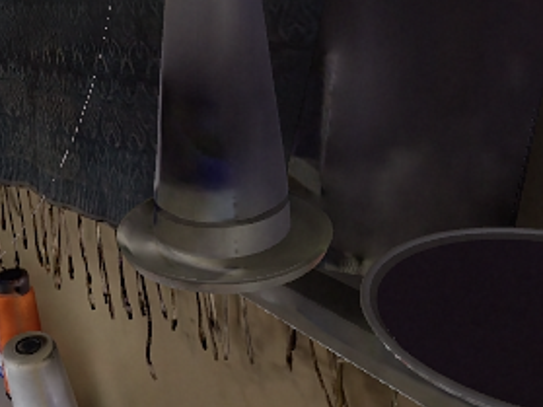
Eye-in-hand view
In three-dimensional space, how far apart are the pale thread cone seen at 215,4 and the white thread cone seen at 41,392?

It's about 38.7 cm.

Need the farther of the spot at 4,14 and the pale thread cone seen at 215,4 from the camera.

The more distant is the spot at 4,14.

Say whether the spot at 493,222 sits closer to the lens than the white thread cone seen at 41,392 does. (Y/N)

Y

